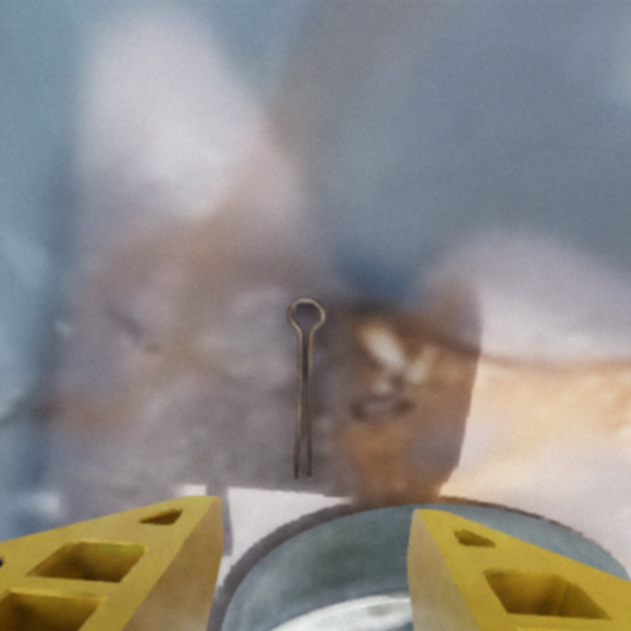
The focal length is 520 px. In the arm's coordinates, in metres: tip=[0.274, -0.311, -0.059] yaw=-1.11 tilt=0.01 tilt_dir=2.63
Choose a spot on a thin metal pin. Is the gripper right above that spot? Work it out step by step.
Thin metal pin: pixel (308, 406)
Spot straight below the gripper: (319, 419)
Offset right in the picture ~ -0.003 m
Offset up in the picture ~ 0.005 m
Picture right, in the arm's axes = (cos(yaw), sin(yaw)) = (cos(-1.11), sin(-1.11)) = (0.445, -0.896)
Picture up, in the arm's axes = (-sin(yaw), cos(yaw)) = (0.896, 0.445)
Move = offset right * picture right + offset up * picture up = -0.003 * (0.445, -0.896) + 0.005 * (0.896, 0.445) = (0.003, 0.005) m
New position = tip + move = (0.274, -0.311) + (0.003, 0.005) = (0.277, -0.306) m
Distance to move = sqrt(0.003**2 + 0.005**2) = 0.006 m
Lined up (within 0.02 m)? 0.006 < 0.02, so yes
